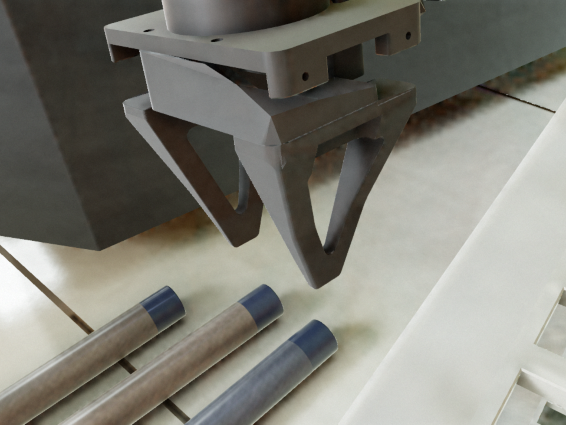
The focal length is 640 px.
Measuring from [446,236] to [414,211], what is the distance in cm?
3.4

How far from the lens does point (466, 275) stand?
0.12 metres

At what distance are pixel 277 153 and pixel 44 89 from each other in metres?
0.21

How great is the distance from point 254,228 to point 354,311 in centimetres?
15.7

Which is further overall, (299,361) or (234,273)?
(234,273)

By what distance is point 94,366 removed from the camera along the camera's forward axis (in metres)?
0.38

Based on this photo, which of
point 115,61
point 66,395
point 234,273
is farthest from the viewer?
point 234,273

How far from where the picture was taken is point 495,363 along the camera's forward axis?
0.337 ft

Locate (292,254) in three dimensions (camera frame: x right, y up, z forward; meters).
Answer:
(0.004, -0.015, 0.233)

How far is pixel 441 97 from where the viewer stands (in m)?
0.52

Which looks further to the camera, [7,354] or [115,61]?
[7,354]

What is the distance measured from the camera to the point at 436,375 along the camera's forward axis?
0.10m

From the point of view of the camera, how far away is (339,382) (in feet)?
1.26

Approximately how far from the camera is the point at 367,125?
216 millimetres

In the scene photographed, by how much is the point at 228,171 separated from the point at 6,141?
14.7 cm

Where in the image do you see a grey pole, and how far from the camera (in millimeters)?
[188,361], 374 millimeters

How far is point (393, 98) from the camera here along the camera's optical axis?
212 millimetres

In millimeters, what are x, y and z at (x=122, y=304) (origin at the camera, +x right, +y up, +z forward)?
(-111, -64, 437)
